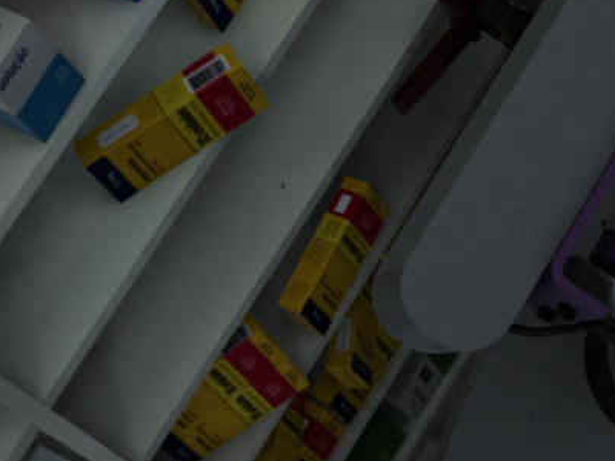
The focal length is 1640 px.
Q: Measure the yellow medicine box near [151, 119] to the spot at pixel [211, 85], straight line.
A: 4.4 centimetres.
Q: distance from camera to the spot at pixel [394, 25]?
A: 125.6 centimetres.
Q: Estimate the distance between the camera and the yellow medicine box near [151, 119].
A: 104.8 centimetres.
Q: From the camera's point of view, is the spot at pixel [340, 77] or the spot at pixel [211, 85] farther away?
A: The spot at pixel [340, 77].
Q: Tell me how far into the scene the spot at pixel [245, 143] sits, measured from the camera.
A: 125.7 centimetres.
